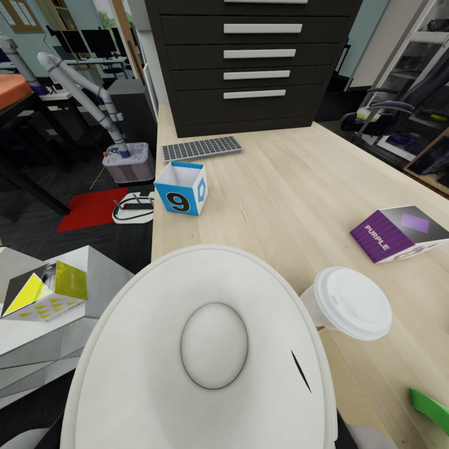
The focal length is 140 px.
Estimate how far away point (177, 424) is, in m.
0.074
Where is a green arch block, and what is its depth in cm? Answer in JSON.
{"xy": [435, 408], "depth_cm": 16.7}
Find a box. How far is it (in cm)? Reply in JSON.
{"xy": [43, 293], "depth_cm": 40.0}
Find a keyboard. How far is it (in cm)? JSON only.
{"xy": [227, 145], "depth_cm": 56.7}
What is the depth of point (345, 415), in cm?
12.8
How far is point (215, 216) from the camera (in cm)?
37.8
